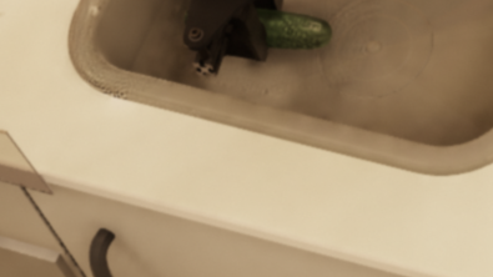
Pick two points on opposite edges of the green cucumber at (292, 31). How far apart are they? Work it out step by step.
True size ≈ 1.9 cm
Edge pixels: (291, 49), (295, 12)
Size in the image = √((295 - 291)² + (49 - 12)²) = 37 px
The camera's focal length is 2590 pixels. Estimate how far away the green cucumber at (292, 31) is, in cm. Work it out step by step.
Depth = focal length · true size / size in the image = 2590 · 1.9 / 37 = 133.0 cm
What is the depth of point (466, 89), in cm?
127.5
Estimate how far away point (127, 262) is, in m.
1.309
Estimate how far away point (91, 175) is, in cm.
122.0
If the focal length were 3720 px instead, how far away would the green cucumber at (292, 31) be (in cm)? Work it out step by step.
Depth = focal length · true size / size in the image = 3720 · 1.9 / 37 = 191.0 cm
